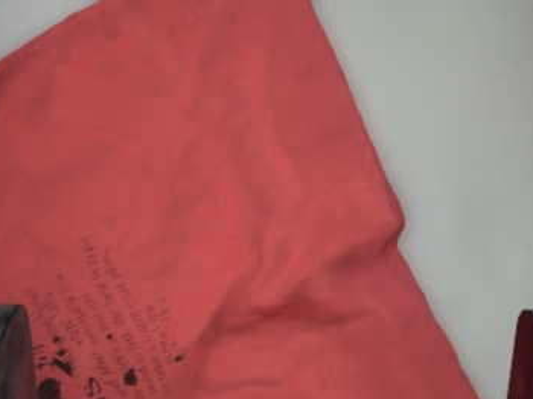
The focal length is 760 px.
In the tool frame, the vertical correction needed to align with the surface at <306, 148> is 1.3 in down.
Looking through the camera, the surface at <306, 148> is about 16.6 in away.
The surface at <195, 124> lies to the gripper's left.
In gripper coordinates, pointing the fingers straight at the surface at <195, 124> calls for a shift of 1.3 in left and 0.7 in down.
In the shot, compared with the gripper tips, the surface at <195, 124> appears higher.
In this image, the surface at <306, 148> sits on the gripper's right.
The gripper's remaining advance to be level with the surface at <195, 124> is 11.6 in.
